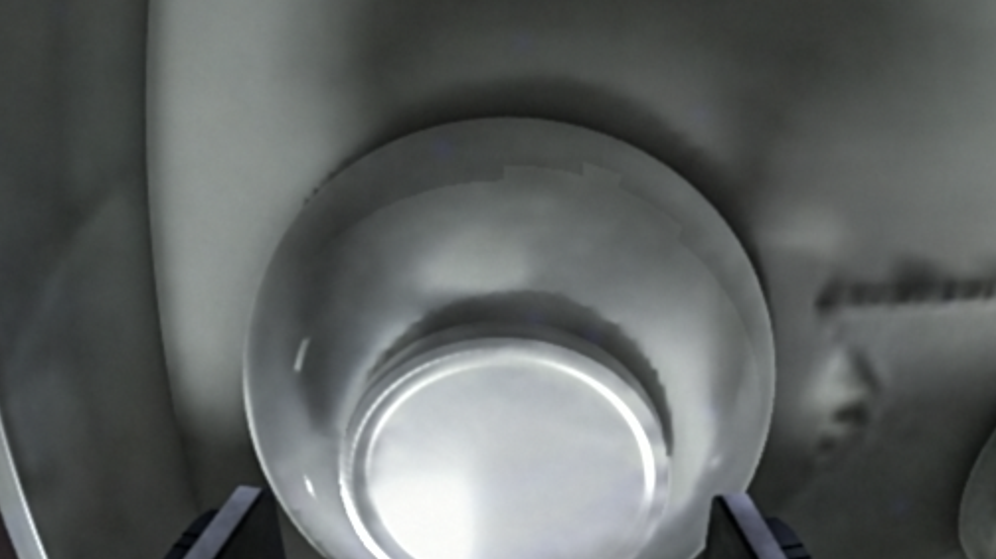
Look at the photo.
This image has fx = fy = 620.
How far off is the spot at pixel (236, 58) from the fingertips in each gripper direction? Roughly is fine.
Left: 7 centimeters, up: 10 centimeters, forward: 5 centimeters.
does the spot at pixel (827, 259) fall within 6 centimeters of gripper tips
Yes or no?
No.
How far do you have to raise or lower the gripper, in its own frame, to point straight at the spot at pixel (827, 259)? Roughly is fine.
Up: 4 centimeters.
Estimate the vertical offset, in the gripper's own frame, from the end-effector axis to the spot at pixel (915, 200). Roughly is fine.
Up: 6 centimeters.
